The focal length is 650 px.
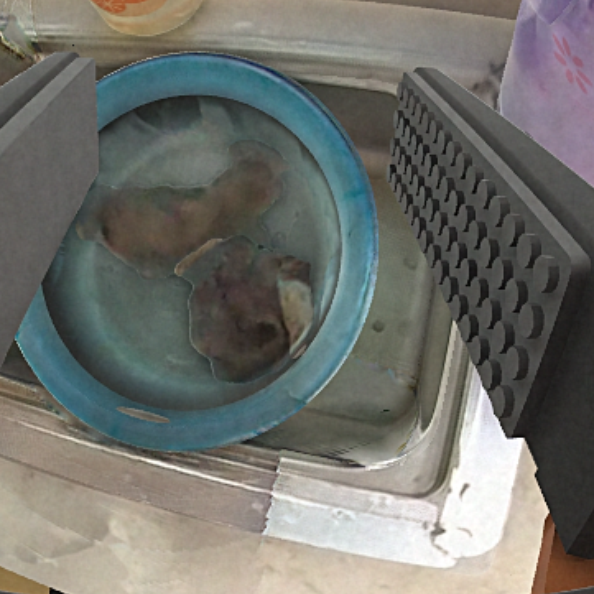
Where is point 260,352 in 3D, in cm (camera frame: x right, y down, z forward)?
(-3.1, 4.8, 55.5)

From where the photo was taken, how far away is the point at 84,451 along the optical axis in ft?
1.64

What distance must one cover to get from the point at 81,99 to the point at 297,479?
425mm

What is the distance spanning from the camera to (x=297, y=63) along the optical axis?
1.621 ft

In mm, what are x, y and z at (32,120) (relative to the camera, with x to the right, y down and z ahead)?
(-30, -20, 67)

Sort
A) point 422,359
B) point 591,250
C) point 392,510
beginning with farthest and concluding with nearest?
point 422,359 → point 392,510 → point 591,250

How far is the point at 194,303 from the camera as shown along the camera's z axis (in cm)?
56.9

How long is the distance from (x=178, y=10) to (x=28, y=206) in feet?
1.55

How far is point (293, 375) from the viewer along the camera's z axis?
484 mm

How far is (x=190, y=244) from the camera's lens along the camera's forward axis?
1.898 feet

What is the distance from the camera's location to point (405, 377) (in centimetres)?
64.5

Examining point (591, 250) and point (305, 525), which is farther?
point (305, 525)

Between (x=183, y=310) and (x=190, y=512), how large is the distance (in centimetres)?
18.7

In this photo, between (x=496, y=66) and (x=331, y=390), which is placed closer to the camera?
(x=496, y=66)

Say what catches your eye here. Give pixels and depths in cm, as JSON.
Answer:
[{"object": "blue plastic basin", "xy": [91, 323], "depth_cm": 57.7}]

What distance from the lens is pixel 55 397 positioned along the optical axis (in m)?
0.51

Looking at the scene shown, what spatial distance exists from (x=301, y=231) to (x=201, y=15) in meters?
0.21

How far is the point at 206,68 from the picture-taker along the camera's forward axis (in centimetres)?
50.0
